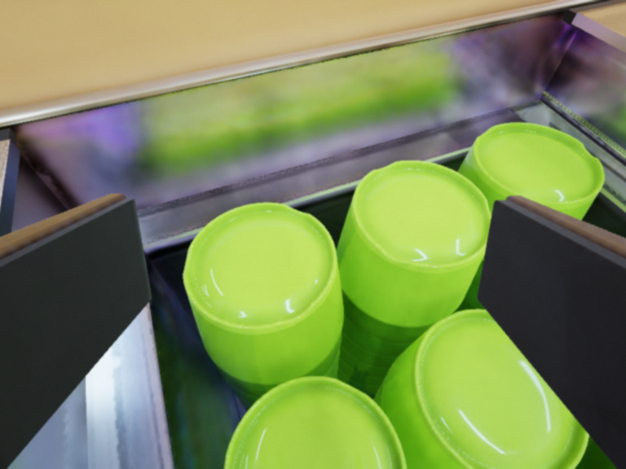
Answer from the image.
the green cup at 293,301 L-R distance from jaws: Left 1.3 cm.
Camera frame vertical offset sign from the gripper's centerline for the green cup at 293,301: Down.
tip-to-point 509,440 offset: Right 9.9 cm, then down 12.7 cm, then forward 5.1 cm.
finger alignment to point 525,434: Right 10.8 cm, then down 12.6 cm.
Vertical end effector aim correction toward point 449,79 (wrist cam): Up.
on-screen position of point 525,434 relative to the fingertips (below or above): Below.
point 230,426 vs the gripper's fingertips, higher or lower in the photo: Lower.
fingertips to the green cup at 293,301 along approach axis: 9.3 cm.
